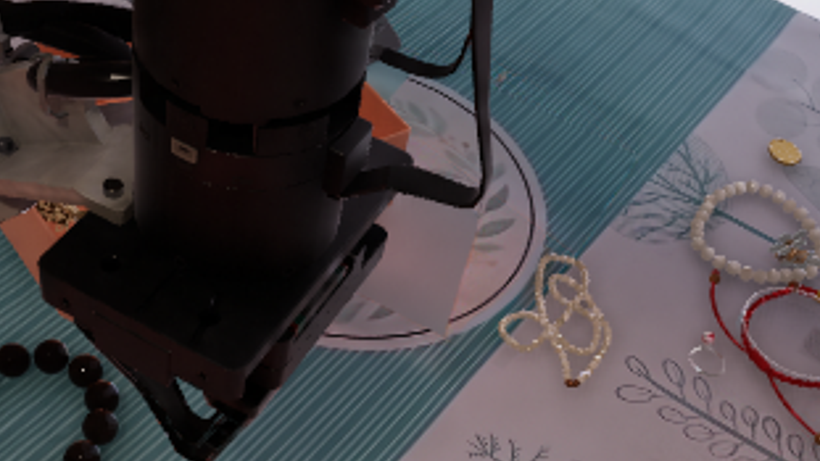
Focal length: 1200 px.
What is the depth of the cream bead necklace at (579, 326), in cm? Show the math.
True span ≈ 4.4 cm
Edge pixels: (535, 296), (608, 347)
Span in pixels = √((608 − 535)² + (347 − 296)²) = 89 px
Distance from the camera = focal length × true span ÷ span in pixels = 1200 × 4.4 ÷ 89 = 59.3 cm
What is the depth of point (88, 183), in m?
0.33
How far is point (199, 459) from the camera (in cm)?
40.0
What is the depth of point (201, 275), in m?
0.32
